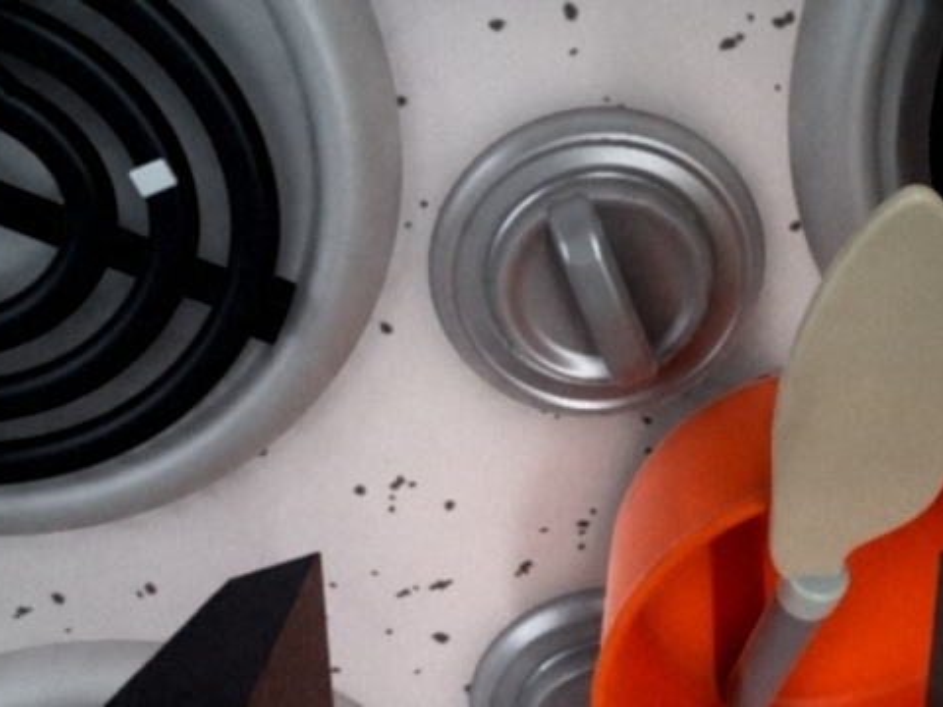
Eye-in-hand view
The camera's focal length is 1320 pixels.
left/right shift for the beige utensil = right 3.4 cm
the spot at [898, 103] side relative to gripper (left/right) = right
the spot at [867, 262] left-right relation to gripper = right
